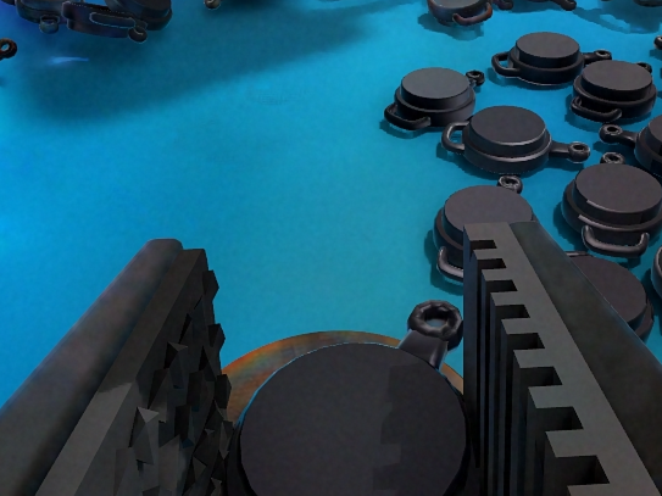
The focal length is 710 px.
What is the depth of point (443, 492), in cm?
5.9
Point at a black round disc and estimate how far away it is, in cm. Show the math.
Location: (627, 89)
Opposite edges: (572, 91), (657, 91)
Apparent span = 657 - 572 = 85 px
True span ~ 2.5 cm
Distance = focal length * true span / apparent span = 710 * 2.5 / 85 = 20.9 cm
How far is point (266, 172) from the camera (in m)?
0.196
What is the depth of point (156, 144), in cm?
21.5
